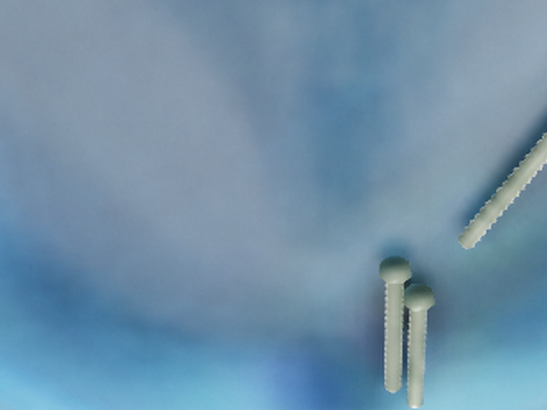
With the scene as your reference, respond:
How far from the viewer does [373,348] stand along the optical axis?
0.502ft

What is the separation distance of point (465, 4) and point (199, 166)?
1.52 inches

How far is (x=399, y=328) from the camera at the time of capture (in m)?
0.146

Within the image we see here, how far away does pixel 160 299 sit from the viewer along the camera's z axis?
5.85 inches

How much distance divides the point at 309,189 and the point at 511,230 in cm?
2.7

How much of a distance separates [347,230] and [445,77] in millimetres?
26

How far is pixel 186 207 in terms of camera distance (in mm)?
138

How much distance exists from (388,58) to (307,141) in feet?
0.050

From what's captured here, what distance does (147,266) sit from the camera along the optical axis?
0.475ft

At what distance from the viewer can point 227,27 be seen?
122 millimetres

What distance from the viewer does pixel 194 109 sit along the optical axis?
5.07 inches

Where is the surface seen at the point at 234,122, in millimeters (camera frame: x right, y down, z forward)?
(-5, -10, 130)

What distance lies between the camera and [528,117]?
0.127 meters

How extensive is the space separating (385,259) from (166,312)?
0.032 meters

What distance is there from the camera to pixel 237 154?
0.436ft

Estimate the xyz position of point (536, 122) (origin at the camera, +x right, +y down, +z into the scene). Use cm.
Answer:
(3.2, -1.0, 12.8)

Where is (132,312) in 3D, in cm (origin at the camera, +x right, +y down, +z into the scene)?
(-1.9, 1.5, 15.0)
